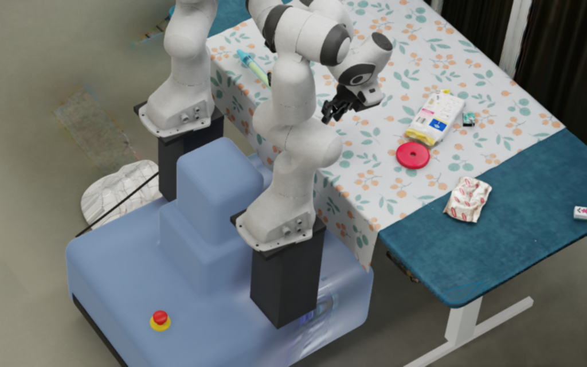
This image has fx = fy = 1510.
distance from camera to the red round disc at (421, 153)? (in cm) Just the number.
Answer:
434
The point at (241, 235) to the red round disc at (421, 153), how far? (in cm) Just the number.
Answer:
61
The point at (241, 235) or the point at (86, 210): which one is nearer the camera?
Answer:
point at (241, 235)
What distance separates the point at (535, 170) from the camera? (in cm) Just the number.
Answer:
435
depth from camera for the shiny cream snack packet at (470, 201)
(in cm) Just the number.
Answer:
420
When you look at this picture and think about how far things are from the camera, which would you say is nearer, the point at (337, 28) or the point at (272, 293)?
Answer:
point at (337, 28)
